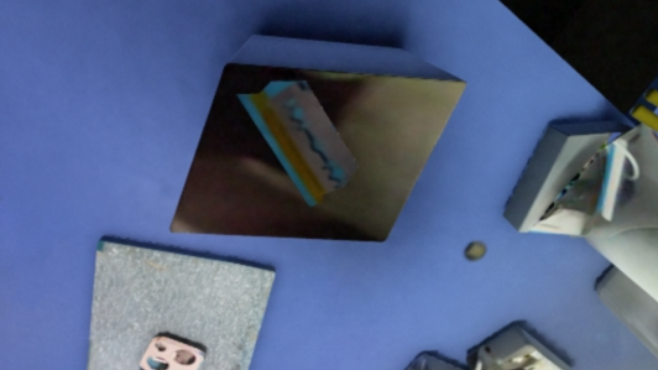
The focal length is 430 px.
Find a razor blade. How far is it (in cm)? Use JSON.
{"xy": [299, 124], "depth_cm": 14.7}
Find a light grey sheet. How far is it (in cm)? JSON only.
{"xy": [179, 307], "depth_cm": 27.8}
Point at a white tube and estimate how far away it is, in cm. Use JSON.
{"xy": [646, 240], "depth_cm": 27.4}
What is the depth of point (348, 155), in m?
0.155
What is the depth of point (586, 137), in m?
0.268
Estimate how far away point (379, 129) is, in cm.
15.5
